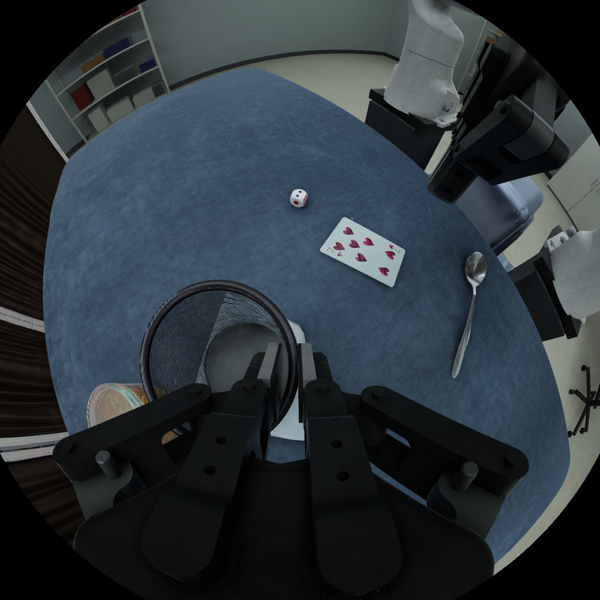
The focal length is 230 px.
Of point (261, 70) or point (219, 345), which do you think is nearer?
point (219, 345)

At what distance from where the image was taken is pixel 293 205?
273 millimetres

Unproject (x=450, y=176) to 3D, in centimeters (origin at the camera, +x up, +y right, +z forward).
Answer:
(7.1, 8.7, 10.1)

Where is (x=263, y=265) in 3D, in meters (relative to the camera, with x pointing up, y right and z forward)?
(0.038, -0.039, 0.248)

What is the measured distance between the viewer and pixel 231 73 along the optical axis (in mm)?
452

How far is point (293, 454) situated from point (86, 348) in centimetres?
29.7

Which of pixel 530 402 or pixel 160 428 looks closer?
pixel 160 428

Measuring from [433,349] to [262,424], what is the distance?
0.22m

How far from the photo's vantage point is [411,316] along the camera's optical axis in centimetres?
23.2

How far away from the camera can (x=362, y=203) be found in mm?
275

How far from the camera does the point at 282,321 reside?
111 millimetres

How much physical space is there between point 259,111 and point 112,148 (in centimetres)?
38.2

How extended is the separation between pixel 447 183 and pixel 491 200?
38.2 centimetres

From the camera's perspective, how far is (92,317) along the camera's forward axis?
228 mm

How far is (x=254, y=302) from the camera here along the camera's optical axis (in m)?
0.12

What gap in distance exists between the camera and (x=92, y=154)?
1.168ft

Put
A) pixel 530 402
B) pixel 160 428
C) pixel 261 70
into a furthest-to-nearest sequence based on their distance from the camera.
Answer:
pixel 261 70 > pixel 530 402 > pixel 160 428
